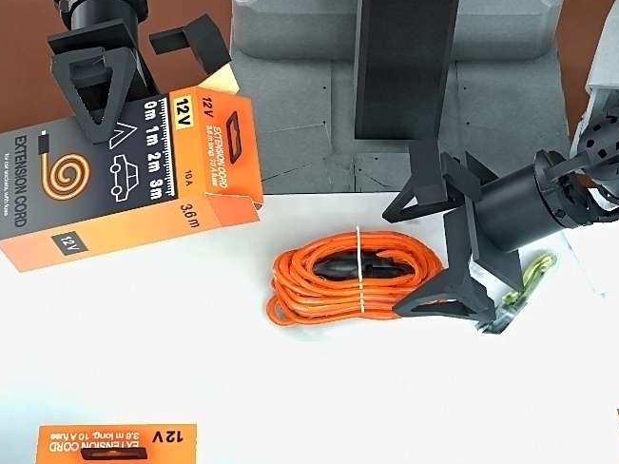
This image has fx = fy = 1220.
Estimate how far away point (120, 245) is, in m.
0.962
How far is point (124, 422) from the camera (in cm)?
99.3
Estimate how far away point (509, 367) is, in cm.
101.2
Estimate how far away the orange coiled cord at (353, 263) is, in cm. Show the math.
True span ≈ 7.3 cm
Edge pixels: (351, 232), (357, 317)
Apparent span = √((357 - 351)² + (317 - 232)²) = 85 px
Depth = focal length × true span / apparent span = 1220 × 7.3 / 85 = 104.8 cm
